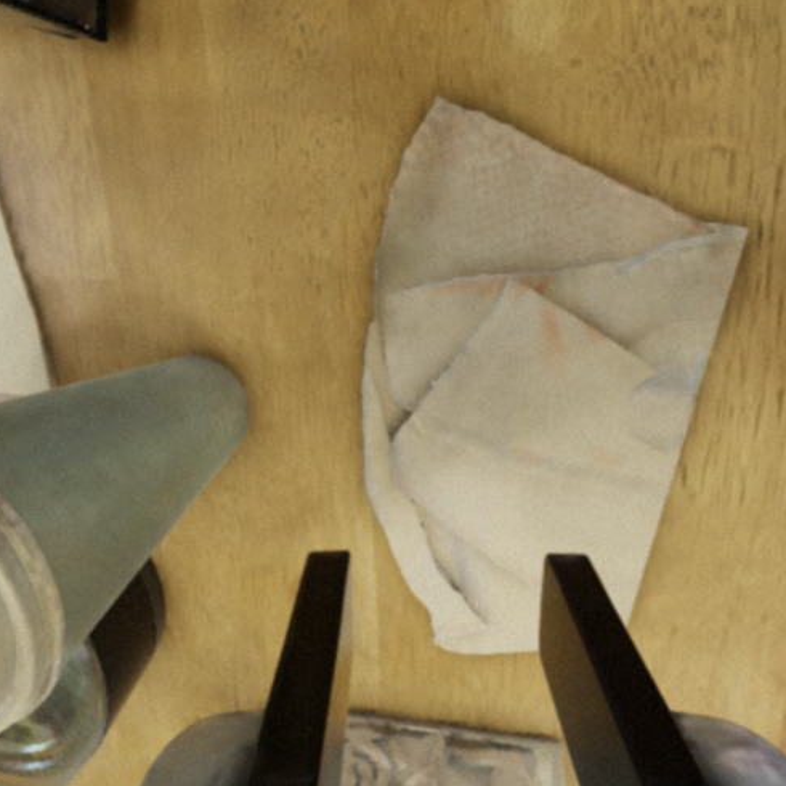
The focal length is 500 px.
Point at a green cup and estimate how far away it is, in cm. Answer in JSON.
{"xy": [109, 456], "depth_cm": 16.2}
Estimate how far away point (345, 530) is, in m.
0.260
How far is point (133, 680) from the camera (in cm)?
27.2
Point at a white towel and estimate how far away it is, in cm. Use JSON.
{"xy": [515, 355], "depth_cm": 20.7}
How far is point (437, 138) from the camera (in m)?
0.202
